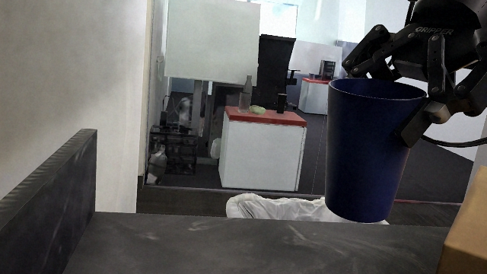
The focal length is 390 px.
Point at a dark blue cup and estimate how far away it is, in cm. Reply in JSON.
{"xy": [362, 104], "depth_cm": 30.8}
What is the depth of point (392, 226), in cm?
50.5
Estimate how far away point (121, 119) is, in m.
0.702
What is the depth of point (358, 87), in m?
0.377
